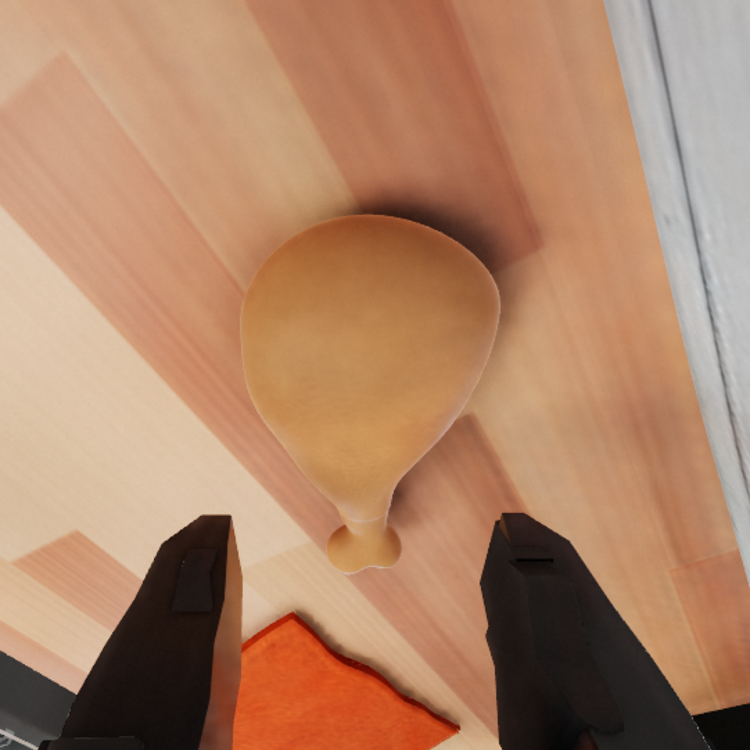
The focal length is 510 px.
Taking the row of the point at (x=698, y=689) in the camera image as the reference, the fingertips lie above it.
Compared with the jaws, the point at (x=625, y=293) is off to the right.
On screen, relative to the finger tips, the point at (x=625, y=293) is higher.
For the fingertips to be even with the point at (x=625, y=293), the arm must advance 4 centimetres.
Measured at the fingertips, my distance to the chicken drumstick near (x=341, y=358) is 4 centimetres.
